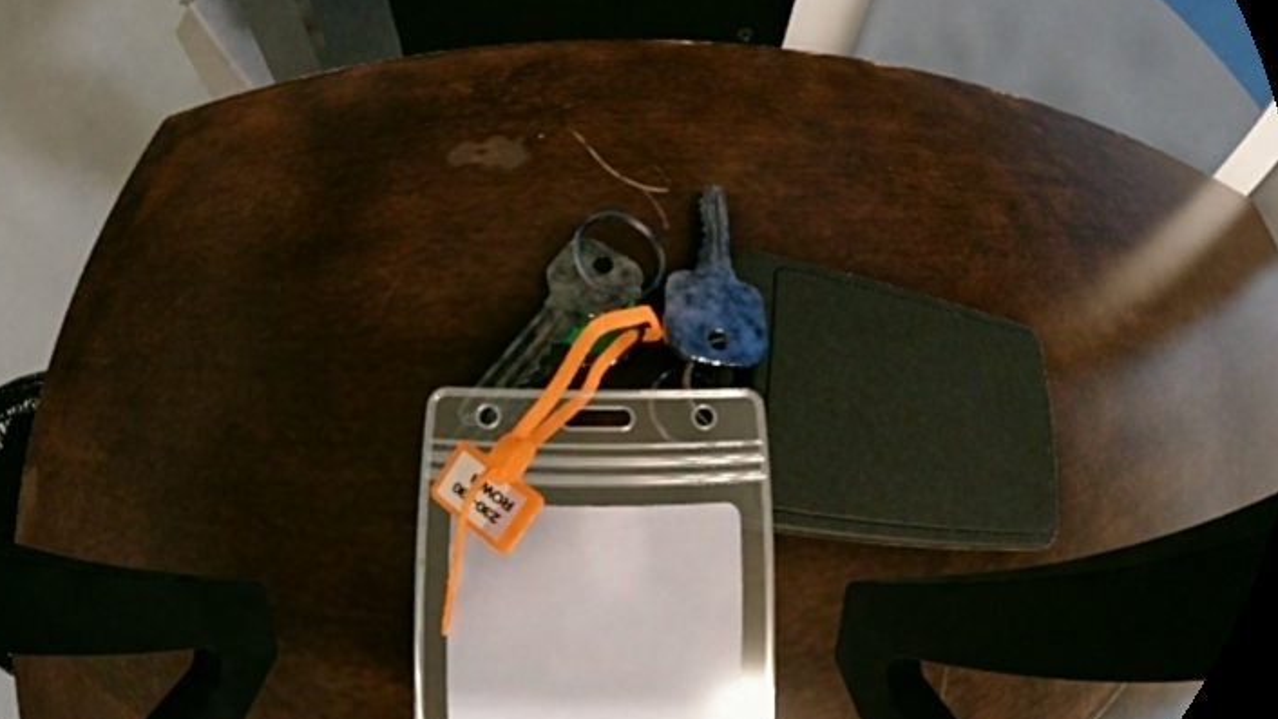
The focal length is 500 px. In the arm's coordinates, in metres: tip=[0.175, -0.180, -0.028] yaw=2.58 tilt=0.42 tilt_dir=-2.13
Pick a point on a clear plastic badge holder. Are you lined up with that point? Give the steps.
Clear plastic badge holder: pixel (574, 647)
Where the gripper would land: (551, 635)
Offset right in the image: about 0.005 m
Offset up in the image: about -0.002 m
Image right, in the arm's axes = (cos(yaw), sin(yaw)) = (cos(2.58), sin(2.58)) = (-0.846, 0.533)
Image up, in the arm's axes = (-sin(yaw), cos(yaw)) = (-0.533, -0.846)
Move = offset right * image right + offset up * image up = 0.005 * (-0.846, 0.533) + (-0.002) * (-0.533, -0.846) = (-0.003, 0.004) m
New position = tip + move = (0.175, -0.180) + (-0.003, 0.004) = (0.172, -0.176) m
Length of the move = sqrt((-0.003)^2 + 0.004^2) = 0.005 m
Lined up (within 0.02 m)? 0.005 < 0.02, so yes
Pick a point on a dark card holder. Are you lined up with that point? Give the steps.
Dark card holder: pixel (898, 446)
Where the gripper would land: (551, 635)
Offset right in the image: about 0.075 m
Offset up in the image: about 0.032 m
Image right, in the arm's axes = (cos(yaw), sin(yaw)) = (cos(2.58), sin(2.58)) = (-0.846, 0.533)
Image up, in the arm's axes = (-sin(yaw), cos(yaw)) = (-0.533, -0.846)
Move = offset right * image right + offset up * image up = 0.075 * (-0.846, 0.533) + 0.032 * (-0.533, -0.846) = (-0.081, 0.013) m
New position = tip + move = (0.175, -0.180) + (-0.081, 0.013) = (0.094, -0.167) m
Length of the move = sqrt((-0.081)^2 + 0.013^2) = 0.082 m
Lined up (within 0.02 m)? 0.082 >= 0.02, so no
